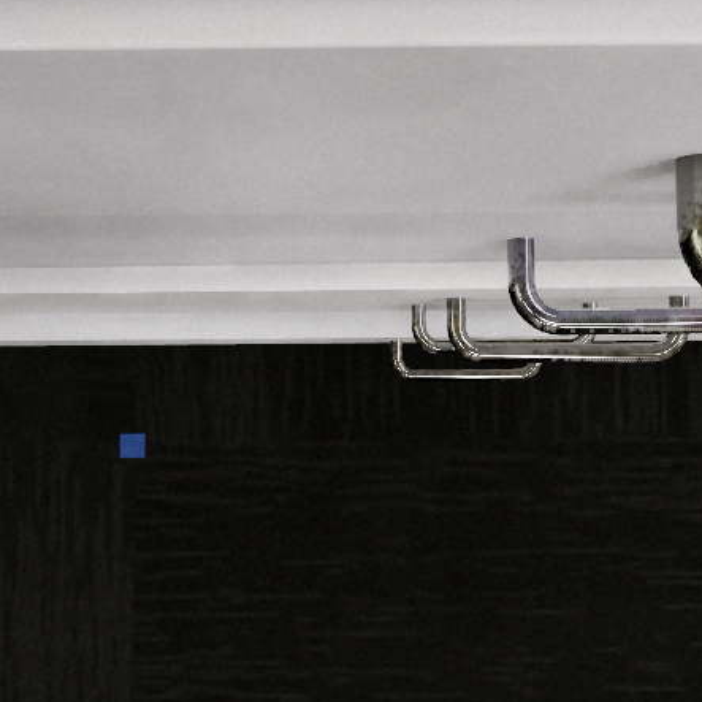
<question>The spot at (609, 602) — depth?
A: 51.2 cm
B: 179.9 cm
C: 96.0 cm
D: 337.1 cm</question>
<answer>C</answer>
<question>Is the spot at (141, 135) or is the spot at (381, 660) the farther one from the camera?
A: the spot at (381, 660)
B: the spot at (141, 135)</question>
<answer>A</answer>
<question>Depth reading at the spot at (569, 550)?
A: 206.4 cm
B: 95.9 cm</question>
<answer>B</answer>
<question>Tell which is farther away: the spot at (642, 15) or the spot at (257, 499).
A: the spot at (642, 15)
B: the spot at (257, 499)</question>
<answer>B</answer>
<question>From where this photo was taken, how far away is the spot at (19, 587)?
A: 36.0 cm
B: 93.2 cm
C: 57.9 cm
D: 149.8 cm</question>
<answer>B</answer>
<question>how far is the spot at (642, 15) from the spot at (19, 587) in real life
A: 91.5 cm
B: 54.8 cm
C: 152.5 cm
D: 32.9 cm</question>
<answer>A</answer>
